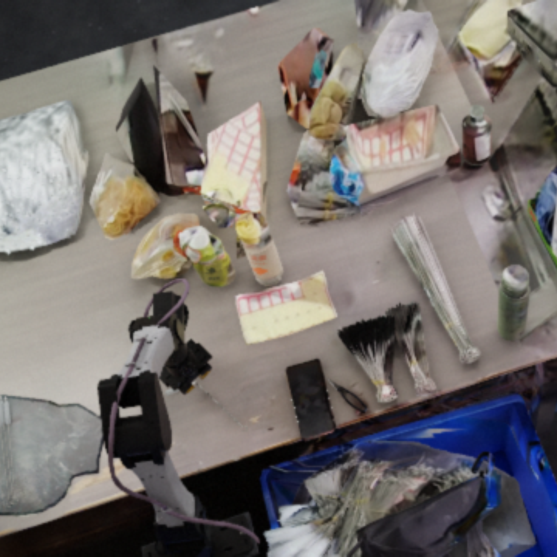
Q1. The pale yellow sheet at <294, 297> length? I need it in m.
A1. 0.20 m.

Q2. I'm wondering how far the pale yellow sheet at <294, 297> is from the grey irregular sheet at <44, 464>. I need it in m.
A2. 0.61 m.

